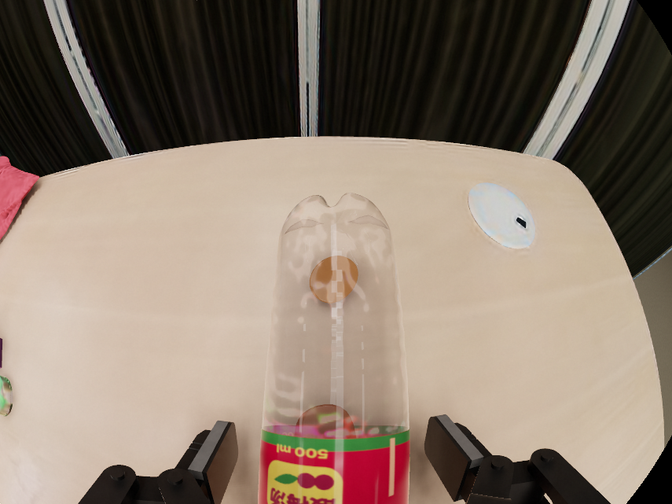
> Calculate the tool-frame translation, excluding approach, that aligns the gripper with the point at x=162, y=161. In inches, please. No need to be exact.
Shift 6 inches left and 7 inches up.
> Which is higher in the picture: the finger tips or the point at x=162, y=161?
The point at x=162, y=161 is higher in the picture.
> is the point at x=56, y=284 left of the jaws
Yes
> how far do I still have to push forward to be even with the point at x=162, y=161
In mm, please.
That'd be 132 millimeters.
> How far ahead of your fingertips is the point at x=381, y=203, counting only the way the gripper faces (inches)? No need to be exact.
4 inches from the fingertips.
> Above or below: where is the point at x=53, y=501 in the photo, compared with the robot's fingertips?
In the photo, the point at x=53, y=501 is below the robot's fingertips.
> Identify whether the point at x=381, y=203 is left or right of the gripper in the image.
Right, judging by the image.
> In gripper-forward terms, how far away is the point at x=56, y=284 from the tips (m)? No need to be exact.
That'd be 0.06 meters.
